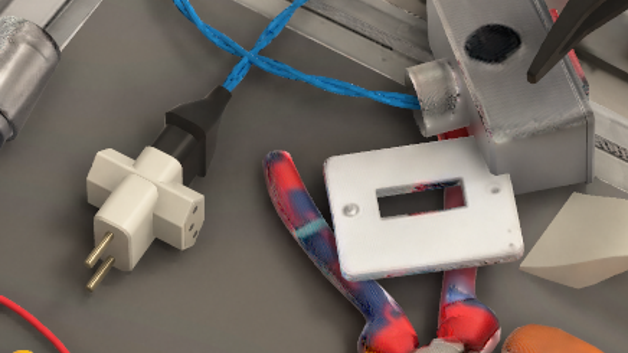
Is the white switch cover plate small enough across to fit a 4 cm opening? Answer: no
Report the depth value at the white plug adapter. I need it in centimetres. A rough figure will do. Answer in a sentence. Answer: The depth of the white plug adapter is 133 cm.
